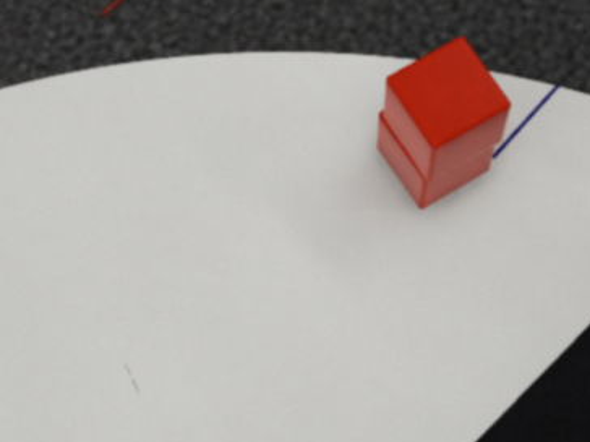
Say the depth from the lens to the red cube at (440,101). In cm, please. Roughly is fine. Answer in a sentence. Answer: The distance from the camera to the red cube at (440,101) is 86 cm.
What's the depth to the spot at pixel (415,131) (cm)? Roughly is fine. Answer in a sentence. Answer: Relative to the camera, the spot at pixel (415,131) sits at a depth of 87 cm.
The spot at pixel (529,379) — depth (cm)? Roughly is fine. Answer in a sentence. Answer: From the lens, the spot at pixel (529,379) is about 91 cm away.
